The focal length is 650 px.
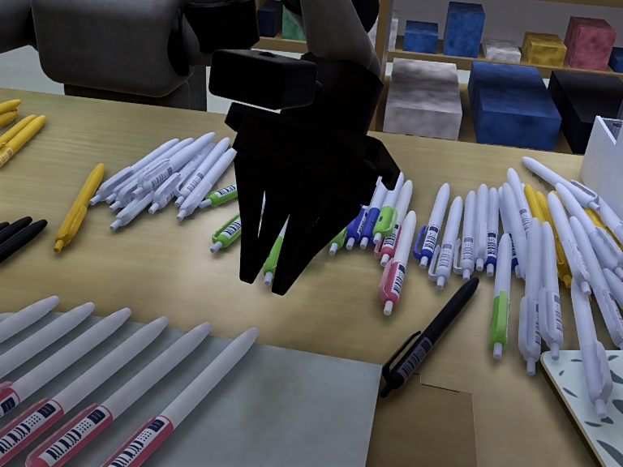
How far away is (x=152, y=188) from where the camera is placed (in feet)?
1.819

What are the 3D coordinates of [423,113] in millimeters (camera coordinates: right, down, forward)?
(267, -284, 1543)

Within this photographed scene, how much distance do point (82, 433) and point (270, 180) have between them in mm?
177

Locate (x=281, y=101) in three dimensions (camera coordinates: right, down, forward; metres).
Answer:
(-0.014, -0.064, 0.314)

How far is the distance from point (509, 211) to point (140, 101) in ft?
1.888

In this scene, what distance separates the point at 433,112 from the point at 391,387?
1247 mm

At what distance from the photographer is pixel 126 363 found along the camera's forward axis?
382 millimetres

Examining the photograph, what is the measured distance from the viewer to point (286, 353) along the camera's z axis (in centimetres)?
39.8

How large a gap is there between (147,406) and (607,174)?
0.443 m

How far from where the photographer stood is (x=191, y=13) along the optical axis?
33.12 inches

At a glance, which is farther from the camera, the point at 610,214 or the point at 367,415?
the point at 610,214

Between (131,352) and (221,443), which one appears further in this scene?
(131,352)

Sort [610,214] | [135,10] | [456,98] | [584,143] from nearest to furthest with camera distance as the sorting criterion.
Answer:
[610,214]
[135,10]
[584,143]
[456,98]

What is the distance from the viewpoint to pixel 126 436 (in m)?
0.336

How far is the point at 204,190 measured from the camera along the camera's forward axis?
0.555m

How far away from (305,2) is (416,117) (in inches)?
46.75

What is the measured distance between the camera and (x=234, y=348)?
38.4cm

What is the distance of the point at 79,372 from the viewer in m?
0.374

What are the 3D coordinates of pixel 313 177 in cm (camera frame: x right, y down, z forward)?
(0.1, -3.2, 37.2)

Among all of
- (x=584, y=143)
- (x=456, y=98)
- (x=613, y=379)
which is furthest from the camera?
(x=456, y=98)

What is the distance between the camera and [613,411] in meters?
0.363

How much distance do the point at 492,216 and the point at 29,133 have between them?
45.3 cm

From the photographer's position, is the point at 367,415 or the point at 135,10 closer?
the point at 367,415
